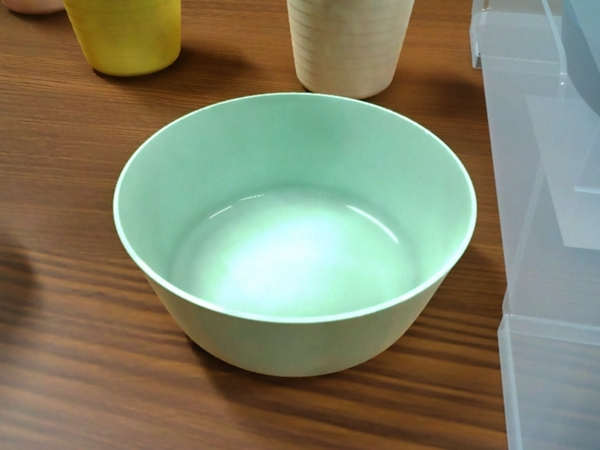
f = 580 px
[request] What's the distance from my viewpoint to the spot at pixel [166, 108]? [cm] Answer in JSON.
[reply] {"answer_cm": 32.0}
[request] Looking at this photo, what's the depth of the mint green bowl seen at [229, 223]? [cm] Answer in JSON.
[reply] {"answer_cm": 24.4}
[request] What is the distance between the spot at pixel [389, 291] and the mint green bowl seen at [229, 223], measured point to point? [cm] Answer in JSON.
[reply] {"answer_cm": 7.4}
[request] If I'm looking through this camera, how far away is the spot at pixel [389, 291]? [cm] Answer in JSON.
[reply] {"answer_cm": 21.7}
